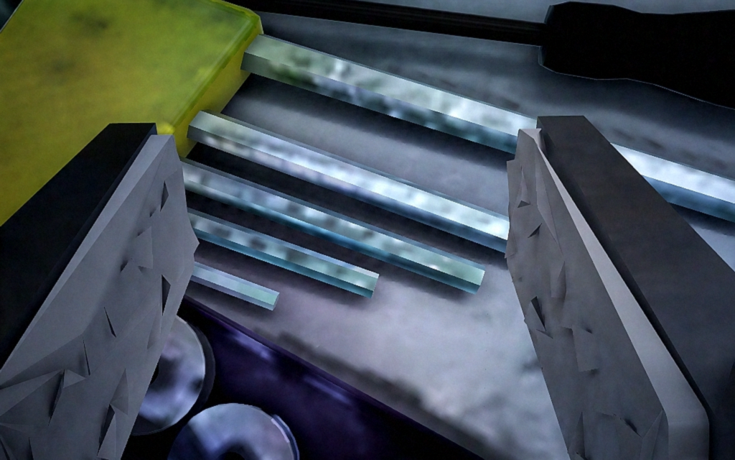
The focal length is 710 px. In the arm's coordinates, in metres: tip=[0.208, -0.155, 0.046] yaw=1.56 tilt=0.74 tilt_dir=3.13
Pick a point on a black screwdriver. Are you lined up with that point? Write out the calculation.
Black screwdriver: pixel (695, 60)
Going straight down, the gripper lands at: (357, 273)
Gap right in the image: about 0.055 m
Gap up in the image: about 0.033 m
Image right, in the arm's axes = (cos(yaw), sin(yaw)) = (cos(1.56), sin(1.56)) = (0.011, 1.000)
Image up, in the arm's axes = (-sin(yaw), cos(yaw)) = (-1.000, 0.011)
Move = gap right * image right + gap up * image up = 0.055 * (0.011, 1.000) + 0.033 * (-1.000, 0.011) = (-0.032, 0.055) m
Goal = tip + move = (0.208, -0.155) + (-0.032, 0.055) = (0.176, -0.100) m
Distance to move = sqrt((-0.032)^2 + 0.055^2) = 0.064 m
Lined up (within 0.02 m)? 0.064 >= 0.02, so no
